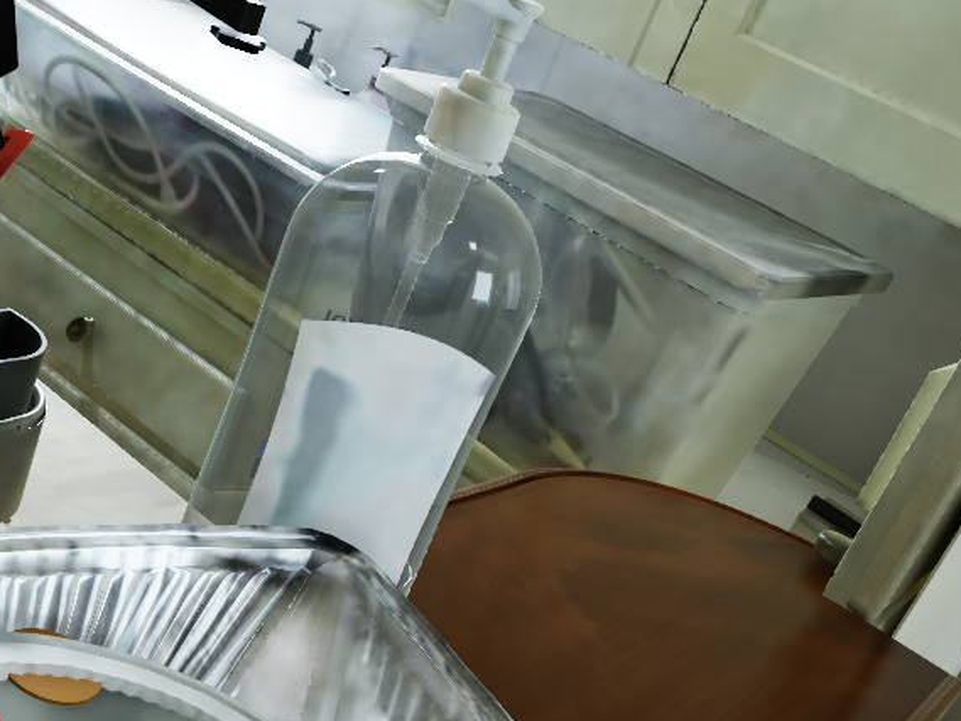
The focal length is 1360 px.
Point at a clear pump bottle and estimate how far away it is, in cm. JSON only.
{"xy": [443, 260], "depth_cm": 48.4}
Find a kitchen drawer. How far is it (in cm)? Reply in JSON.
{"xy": [151, 385], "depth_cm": 148.4}
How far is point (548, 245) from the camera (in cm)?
117.4
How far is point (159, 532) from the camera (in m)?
0.465
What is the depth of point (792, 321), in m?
1.172
